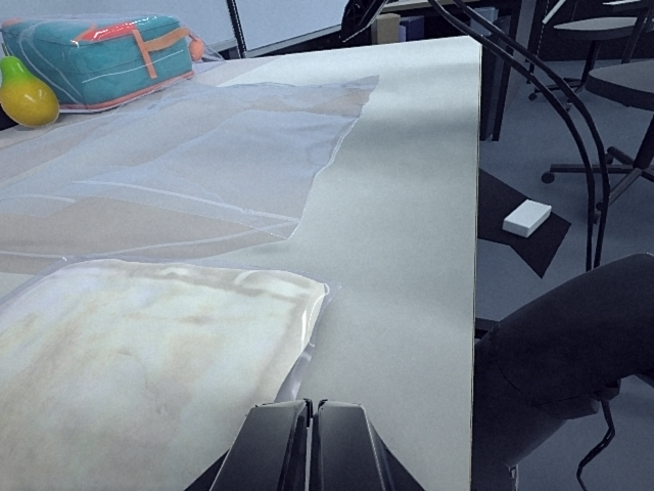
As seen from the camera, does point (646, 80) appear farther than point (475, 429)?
Yes

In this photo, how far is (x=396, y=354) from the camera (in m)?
0.11

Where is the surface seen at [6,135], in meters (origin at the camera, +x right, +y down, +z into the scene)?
(-0.443, -0.152, 0.471)

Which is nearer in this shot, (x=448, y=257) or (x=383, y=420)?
(x=383, y=420)

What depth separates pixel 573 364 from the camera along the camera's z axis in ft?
0.92

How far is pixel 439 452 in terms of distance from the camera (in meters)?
0.09

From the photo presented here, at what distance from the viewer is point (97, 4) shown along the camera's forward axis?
0.89 meters

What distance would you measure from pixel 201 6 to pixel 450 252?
4.722ft

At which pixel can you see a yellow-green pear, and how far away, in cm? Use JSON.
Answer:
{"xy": [44, 109], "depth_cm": 47.3}

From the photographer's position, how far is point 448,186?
196mm

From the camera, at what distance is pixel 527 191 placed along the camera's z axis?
1.61 m

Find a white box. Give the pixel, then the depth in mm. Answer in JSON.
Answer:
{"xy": [525, 224], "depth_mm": 1320}

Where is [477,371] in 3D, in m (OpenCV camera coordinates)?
(0.167, 0.140, 0.377)

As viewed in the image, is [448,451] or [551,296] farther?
[551,296]

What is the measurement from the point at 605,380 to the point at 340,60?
1.915 feet

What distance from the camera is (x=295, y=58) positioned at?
70.4 cm

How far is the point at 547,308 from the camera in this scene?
31.8cm

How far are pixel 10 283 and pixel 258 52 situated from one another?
1.58 metres
